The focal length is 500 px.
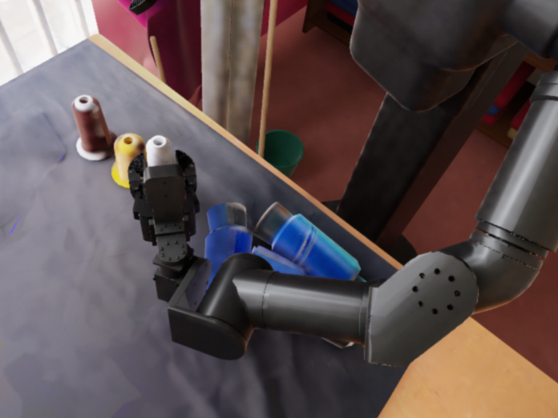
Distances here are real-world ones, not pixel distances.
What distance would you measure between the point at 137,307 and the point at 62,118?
427mm

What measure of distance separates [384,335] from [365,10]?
0.456 m

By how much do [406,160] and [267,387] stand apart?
0.549 meters

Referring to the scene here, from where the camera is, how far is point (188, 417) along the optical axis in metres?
0.726

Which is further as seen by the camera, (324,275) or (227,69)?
(227,69)

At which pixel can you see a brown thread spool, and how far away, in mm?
[90, 142], 905 mm

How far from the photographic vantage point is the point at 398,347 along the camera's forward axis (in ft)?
1.629

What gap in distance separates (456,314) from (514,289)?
74mm

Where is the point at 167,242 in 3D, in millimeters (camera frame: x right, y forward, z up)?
(-143, 637, -43)

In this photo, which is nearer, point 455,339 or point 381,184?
point 455,339

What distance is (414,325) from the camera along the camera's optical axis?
491mm

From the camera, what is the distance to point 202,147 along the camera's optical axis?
0.982m

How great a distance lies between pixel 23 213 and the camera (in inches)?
33.97

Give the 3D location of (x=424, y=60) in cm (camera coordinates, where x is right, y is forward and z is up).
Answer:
(19.3, 65.9, 19.7)

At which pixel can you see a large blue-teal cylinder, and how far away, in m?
(281, 224), 0.834 m

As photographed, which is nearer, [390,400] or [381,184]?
[390,400]

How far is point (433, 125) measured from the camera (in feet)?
3.064

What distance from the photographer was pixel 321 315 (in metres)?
0.568

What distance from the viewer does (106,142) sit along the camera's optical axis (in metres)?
0.925
